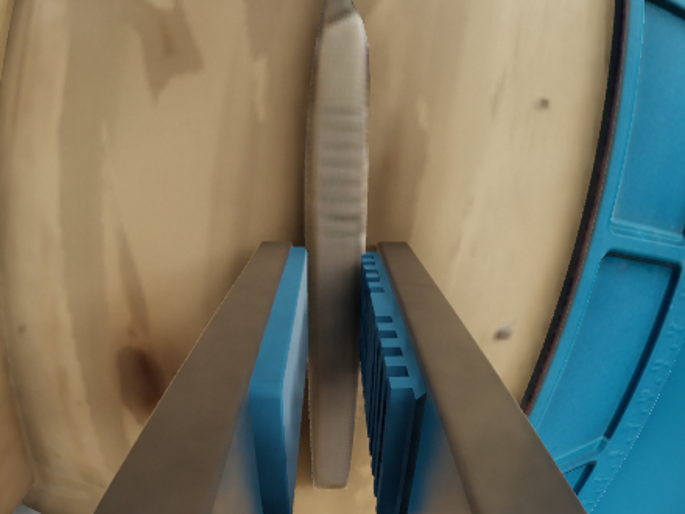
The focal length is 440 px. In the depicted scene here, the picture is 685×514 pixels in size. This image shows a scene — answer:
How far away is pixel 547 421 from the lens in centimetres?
9.7

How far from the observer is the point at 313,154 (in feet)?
0.243

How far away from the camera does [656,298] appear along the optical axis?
3.46 inches

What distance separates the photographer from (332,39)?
68 mm

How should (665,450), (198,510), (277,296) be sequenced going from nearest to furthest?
(198,510) → (277,296) → (665,450)

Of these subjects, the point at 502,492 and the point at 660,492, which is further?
the point at 660,492

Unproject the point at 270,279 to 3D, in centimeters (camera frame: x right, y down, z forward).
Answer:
(-1.0, 0.3, 6.2)

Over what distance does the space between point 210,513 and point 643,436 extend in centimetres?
13.1

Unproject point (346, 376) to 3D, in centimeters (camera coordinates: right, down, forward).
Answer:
(0.1, 2.4, 8.7)

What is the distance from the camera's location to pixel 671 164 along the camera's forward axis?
78 millimetres

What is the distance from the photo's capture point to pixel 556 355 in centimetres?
8.9

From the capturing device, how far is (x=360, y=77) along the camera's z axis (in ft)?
0.229

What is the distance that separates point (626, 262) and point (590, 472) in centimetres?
6.3

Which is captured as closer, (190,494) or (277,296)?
(190,494)

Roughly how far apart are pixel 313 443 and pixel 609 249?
0.077 metres

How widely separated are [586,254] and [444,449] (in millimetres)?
67

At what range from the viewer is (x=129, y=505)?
22mm
